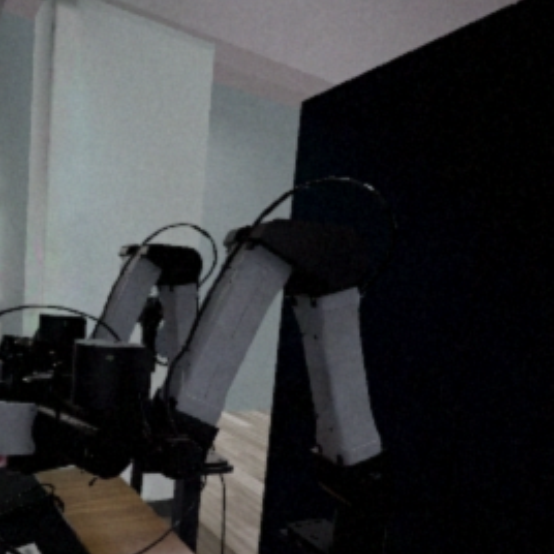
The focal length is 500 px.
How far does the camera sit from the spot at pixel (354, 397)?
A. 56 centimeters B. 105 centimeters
A

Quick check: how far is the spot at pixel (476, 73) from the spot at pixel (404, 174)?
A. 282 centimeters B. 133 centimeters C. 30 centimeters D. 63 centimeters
C

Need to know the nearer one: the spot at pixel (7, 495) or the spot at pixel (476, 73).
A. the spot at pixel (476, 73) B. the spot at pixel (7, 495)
B

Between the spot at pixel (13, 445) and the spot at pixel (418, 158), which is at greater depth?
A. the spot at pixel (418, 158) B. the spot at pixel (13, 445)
A

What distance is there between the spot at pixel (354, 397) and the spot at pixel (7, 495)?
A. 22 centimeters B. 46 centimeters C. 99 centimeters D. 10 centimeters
B

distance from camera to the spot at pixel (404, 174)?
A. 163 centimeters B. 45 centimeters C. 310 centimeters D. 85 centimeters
A

